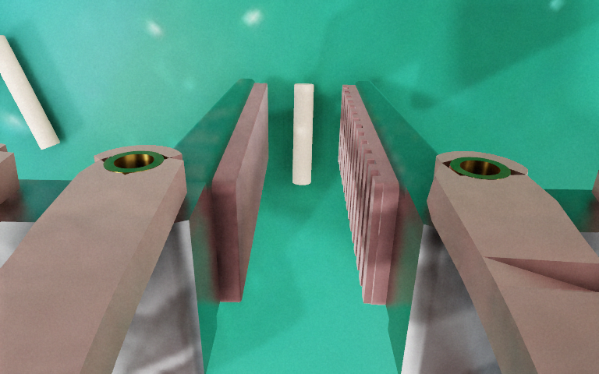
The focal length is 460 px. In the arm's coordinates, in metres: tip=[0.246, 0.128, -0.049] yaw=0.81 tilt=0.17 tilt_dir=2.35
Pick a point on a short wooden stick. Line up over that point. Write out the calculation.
Short wooden stick: at (22, 98)
Going straight down, the gripper lands at: (303, 119)
Error right in the picture ~ -0.073 m
Error up in the picture ~ 0.004 m
Picture right, in the arm's axes = (cos(yaw), sin(yaw)) = (cos(0.81), sin(0.81)) = (0.689, 0.724)
Picture up, in the arm's axes = (-sin(yaw), cos(yaw)) = (-0.724, 0.689)
Move = error right * picture right + error up * picture up = -0.073 * (0.689, 0.724) + 0.004 * (-0.724, 0.689) = (-0.053, -0.050) m
New position = tip + move = (0.246, 0.128) + (-0.053, -0.050) = (0.193, 0.078) m
Distance to move = sqrt((-0.053)**2 + (-0.050)**2) = 0.073 m
Lined up before the move (within 0.02 m)? 0.073 >= 0.02, so no
